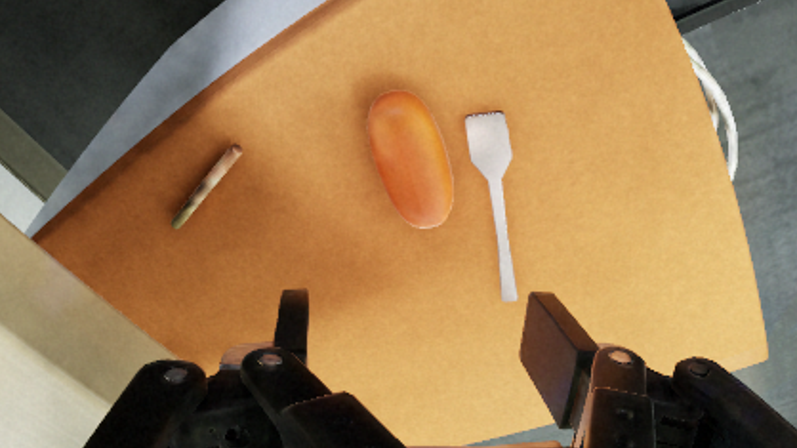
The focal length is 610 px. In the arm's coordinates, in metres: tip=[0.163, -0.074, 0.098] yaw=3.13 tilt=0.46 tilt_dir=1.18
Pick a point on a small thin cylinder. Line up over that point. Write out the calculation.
Small thin cylinder: at (227, 164)
Where the gripper would land: (438, 49)
Error right in the picture ≈ -0.114 m
Error up in the picture ≈ -0.085 m
Picture right, in the arm's axes = (cos(yaw), sin(yaw)) = (cos(3.13), sin(3.13)) = (-1.000, 0.012)
Picture up, in the arm's axes = (-sin(yaw), cos(yaw)) = (-0.012, -1.000)
Move = error right × picture right + error up × picture up = -0.114 × (-1.000, 0.012) + (-0.085) × (-0.012, -1.000) = (0.115, 0.084) m
Goal = tip + move = (0.163, -0.074) + (0.115, 0.084) = (0.278, 0.010) m
Distance to move = √(0.115² + 0.084²) = 0.142 m
Already lined up (within 0.02 m)? 0.142 ≥ 0.02, so no
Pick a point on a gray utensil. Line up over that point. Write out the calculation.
Gray utensil: at (494, 149)
Where the gripper would land: (438, 49)
Error right in the picture ≈ 0.039 m
Error up in the picture ≈ -0.055 m
Picture right, in the arm's axes = (cos(yaw), sin(yaw)) = (cos(3.13), sin(3.13)) = (-1.000, 0.012)
Picture up, in the arm's axes = (-sin(yaw), cos(yaw)) = (-0.012, -1.000)
Move = error right × picture right + error up × picture up = 0.039 × (-1.000, 0.012) + (-0.055) × (-0.012, -1.000) = (-0.038, 0.055) m
Goal = tip + move = (0.163, -0.074) + (-0.038, 0.055) = (0.125, -0.019) m
Distance to move = √((-0.038)² + 0.055²) = 0.067 m
Already lined up (within 0.02 m)? 0.067 ≥ 0.02, so no
